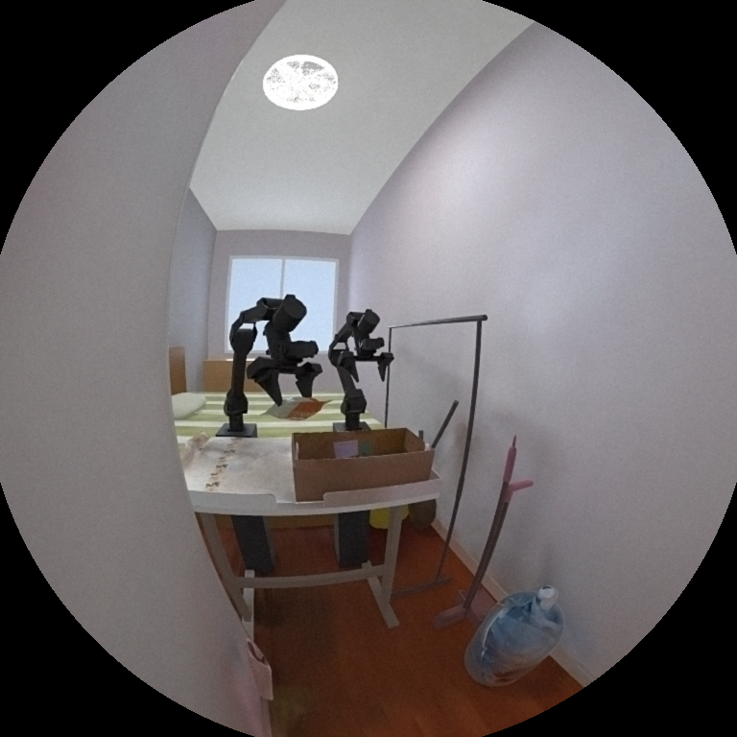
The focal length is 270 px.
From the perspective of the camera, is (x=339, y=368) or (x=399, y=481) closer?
(x=399, y=481)

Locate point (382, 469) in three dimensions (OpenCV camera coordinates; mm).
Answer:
(30, 221, 552)

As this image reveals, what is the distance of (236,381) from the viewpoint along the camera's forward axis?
0.840m

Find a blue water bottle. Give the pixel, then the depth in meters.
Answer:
(526, 614), 0.414 meters

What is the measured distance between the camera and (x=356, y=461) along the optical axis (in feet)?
1.754

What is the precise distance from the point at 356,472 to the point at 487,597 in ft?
3.321

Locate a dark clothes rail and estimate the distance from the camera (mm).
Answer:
(467, 442), 830 mm

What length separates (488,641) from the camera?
0.413m

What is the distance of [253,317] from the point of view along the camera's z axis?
2.190ft

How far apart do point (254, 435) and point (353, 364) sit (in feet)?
1.612

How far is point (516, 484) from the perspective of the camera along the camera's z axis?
647 millimetres

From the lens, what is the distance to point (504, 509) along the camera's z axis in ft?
2.144

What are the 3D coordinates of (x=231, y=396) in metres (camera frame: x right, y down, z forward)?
(-0.483, 0.100, 0.850)

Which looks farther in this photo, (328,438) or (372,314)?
(372,314)

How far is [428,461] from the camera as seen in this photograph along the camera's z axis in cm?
57.9

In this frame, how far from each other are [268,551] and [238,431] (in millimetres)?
591

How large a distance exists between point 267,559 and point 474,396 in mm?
1143

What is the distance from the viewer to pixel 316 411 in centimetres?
55.8
